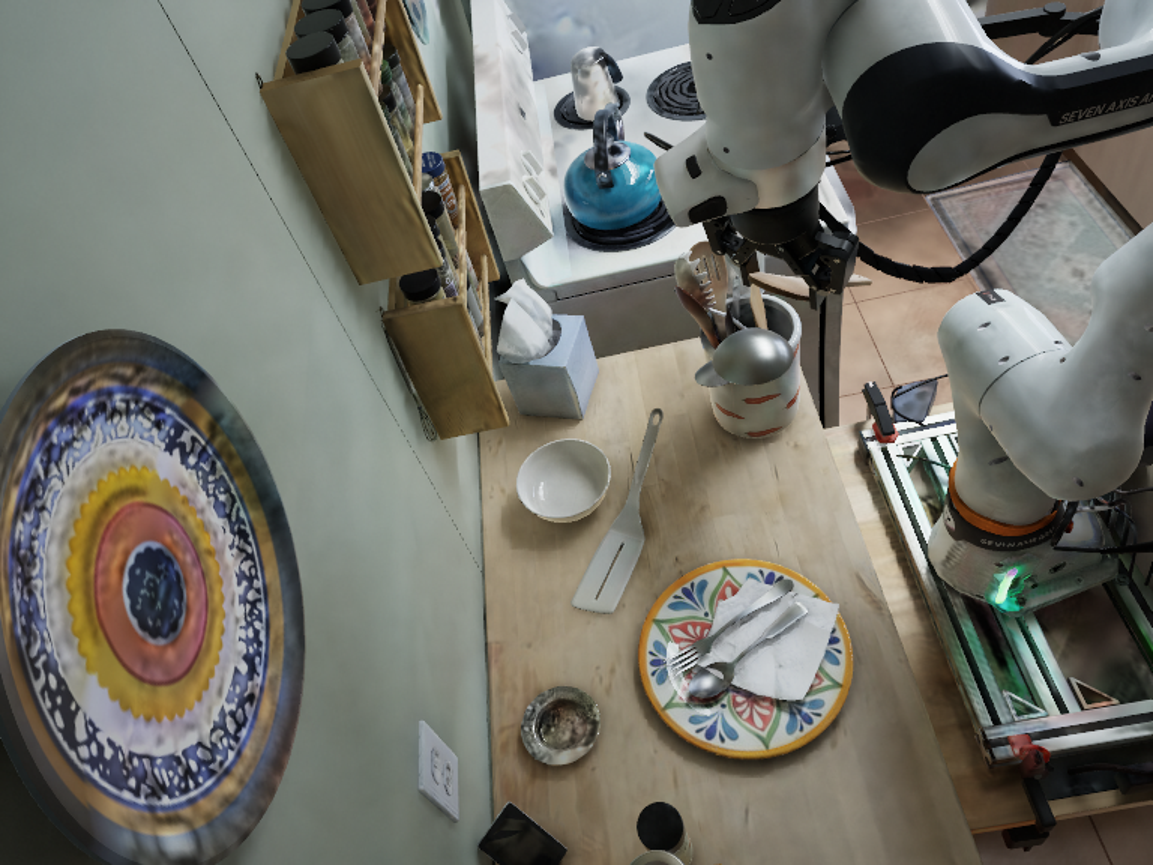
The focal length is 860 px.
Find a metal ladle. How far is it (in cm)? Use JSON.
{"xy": [751, 356], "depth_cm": 102.6}
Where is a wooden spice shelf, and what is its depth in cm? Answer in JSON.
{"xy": [370, 210], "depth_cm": 89.5}
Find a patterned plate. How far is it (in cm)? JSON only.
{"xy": [745, 729], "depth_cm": 103.5}
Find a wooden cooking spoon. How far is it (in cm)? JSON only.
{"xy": [769, 281], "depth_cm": 81.0}
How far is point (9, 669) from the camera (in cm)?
33.7
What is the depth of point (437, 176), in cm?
116.9
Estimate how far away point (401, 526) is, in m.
0.94
